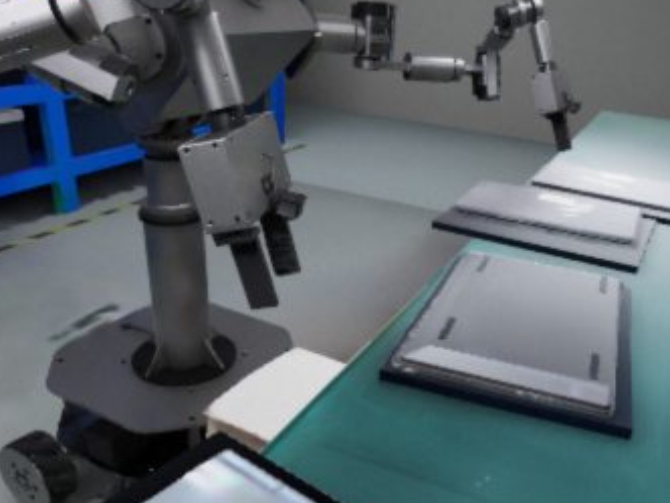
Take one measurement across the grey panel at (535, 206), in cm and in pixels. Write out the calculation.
True size: about 36.6 cm
Opposite edges: (468, 193), (637, 226)
Size in the image = sqrt((637 - 468)^2 + (226 - 193)^2) = 172 px
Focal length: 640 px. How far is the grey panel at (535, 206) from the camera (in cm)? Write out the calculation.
Distance from the camera = focal length * true size / size in the image = 640 * 36.6 / 172 = 136.2 cm
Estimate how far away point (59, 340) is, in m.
2.222
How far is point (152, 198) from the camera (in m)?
1.395
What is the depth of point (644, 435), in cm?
75.6
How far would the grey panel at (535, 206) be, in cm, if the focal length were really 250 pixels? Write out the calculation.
Distance from the camera = focal length * true size / size in the image = 250 * 36.6 / 172 = 53.2 cm
